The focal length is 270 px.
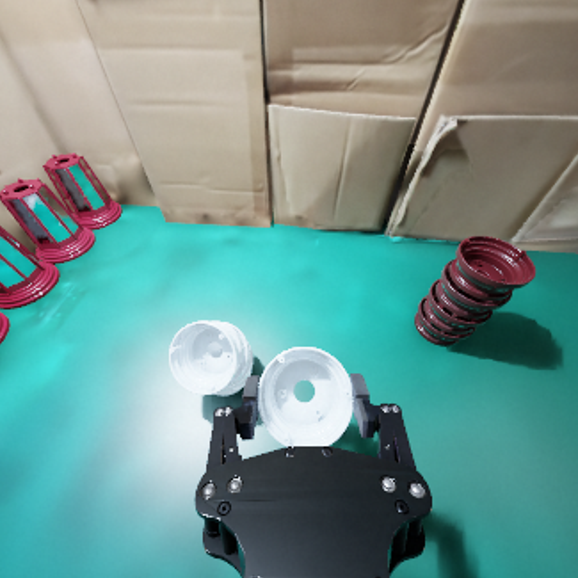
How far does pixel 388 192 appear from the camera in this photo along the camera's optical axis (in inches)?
14.19

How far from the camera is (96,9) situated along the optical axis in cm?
24.0

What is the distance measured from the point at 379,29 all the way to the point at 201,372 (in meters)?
0.36

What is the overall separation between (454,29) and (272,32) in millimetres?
173

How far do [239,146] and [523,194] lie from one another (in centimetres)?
37.9

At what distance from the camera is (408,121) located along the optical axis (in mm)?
286

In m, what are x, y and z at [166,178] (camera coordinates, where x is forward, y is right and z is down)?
(0.377, -0.181, -0.165)

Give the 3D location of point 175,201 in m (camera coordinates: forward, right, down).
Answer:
(0.407, -0.180, -0.141)

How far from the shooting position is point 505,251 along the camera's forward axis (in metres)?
0.25

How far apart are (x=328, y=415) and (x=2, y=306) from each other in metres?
0.41

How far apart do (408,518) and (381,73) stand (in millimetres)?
358

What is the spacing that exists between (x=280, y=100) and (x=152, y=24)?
14.2 centimetres

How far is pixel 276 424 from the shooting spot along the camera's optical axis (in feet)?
0.58

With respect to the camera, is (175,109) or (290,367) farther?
(175,109)

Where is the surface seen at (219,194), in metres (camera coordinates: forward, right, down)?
(0.392, -0.107, -0.147)

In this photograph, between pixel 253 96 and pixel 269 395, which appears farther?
pixel 253 96

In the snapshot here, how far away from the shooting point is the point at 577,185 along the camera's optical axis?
0.35m

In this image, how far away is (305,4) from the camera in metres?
0.23

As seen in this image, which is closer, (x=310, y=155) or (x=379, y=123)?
(x=379, y=123)

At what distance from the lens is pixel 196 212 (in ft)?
1.38

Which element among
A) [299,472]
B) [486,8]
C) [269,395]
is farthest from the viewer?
[486,8]

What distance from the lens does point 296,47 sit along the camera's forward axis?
25.6cm

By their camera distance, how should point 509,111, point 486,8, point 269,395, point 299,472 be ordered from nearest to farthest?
point 299,472 → point 269,395 → point 486,8 → point 509,111
